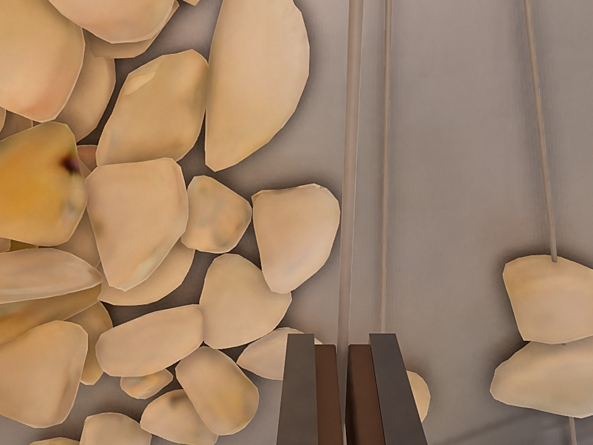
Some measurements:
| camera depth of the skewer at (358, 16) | 7 cm |
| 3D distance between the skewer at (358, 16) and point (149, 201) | 10 cm |
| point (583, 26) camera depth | 17 cm |
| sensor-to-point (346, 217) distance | 8 cm |
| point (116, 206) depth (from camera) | 17 cm |
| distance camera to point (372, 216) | 20 cm |
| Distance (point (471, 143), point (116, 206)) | 10 cm |
